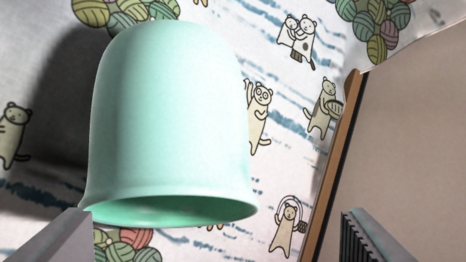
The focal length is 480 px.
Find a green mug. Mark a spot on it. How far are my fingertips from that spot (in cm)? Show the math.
Where the fingertips would meet: pixel (217, 226), depth ≈ 15.6 cm
Green mug: pixel (165, 114), depth ≈ 20.4 cm
Forward = object depth - fingertip depth = 20.4 - 15.6 = 4.8 cm
Right of the fingertips ≈ -2.4 cm
Down from the fingertips ≈ -3.8 cm
Total distance = sqrt(forward^2 + right^2 + down^2) = sqrt(4.8^2 + (-2.4)^2 + (-3.8)^2) = 6.6 cm
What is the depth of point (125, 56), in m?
0.219
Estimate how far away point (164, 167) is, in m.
0.196
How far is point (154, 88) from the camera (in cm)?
20.8
